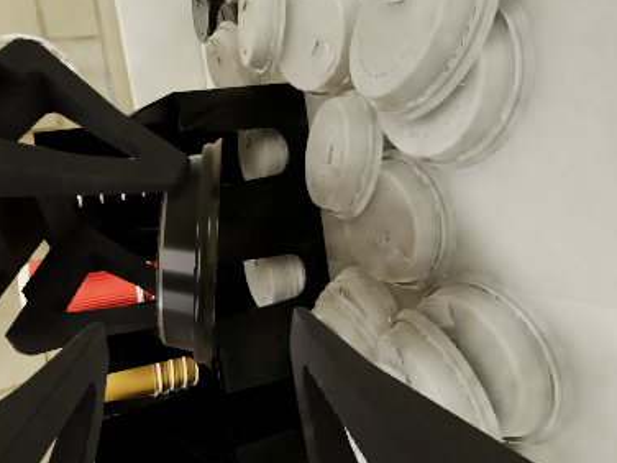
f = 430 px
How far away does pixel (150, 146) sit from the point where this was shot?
5.1 inches.
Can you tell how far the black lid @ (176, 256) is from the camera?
4.7 inches.
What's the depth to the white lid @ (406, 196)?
9.4 inches.
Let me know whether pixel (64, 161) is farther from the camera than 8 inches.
Nope.
